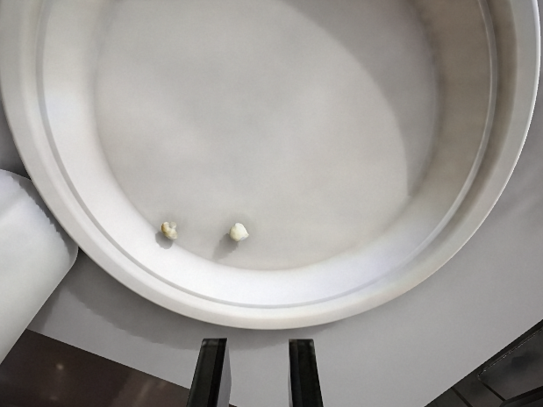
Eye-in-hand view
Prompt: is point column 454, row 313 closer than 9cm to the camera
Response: no

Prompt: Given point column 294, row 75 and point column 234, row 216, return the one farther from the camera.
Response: Checking point column 294, row 75 against point column 234, row 216, the farther from the camera turns out to be point column 234, row 216.

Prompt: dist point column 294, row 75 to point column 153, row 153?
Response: The estimated distance from point column 153, row 153 to point column 294, row 75 is 7.7cm.

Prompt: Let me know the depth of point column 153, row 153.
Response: By my estimate, point column 153, row 153 is 15.9cm from the camera.

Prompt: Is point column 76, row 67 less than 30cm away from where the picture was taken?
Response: yes

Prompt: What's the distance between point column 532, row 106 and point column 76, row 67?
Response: Point column 532, row 106 and point column 76, row 67 sit about 19.1cm from each other.

